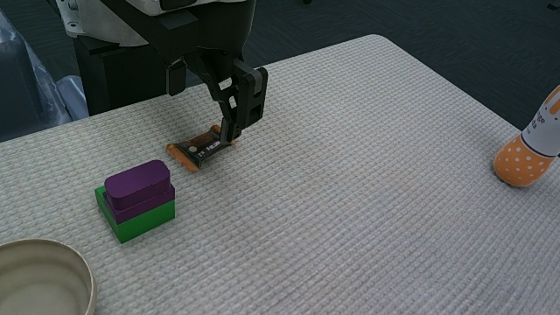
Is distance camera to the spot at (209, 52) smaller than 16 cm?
nope

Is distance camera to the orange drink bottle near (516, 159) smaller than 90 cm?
yep

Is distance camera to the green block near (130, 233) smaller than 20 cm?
nope

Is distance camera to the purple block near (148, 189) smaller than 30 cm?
nope

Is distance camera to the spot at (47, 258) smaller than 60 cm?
yep

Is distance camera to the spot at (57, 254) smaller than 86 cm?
yep

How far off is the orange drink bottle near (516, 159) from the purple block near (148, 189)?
Straight line: 50.4 cm.

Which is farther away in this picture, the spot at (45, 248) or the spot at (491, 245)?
I think the spot at (491, 245).

